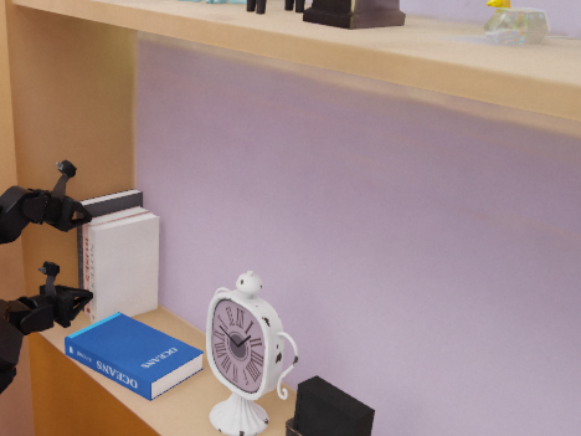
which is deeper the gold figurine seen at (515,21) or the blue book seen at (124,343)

The blue book sits farther back.

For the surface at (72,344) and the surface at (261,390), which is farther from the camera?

The surface at (72,344), it's more distant.

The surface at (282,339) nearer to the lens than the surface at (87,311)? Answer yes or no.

yes

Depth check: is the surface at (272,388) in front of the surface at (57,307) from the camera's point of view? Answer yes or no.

yes

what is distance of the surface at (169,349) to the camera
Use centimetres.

The surface at (169,349) sits about 150 cm away.

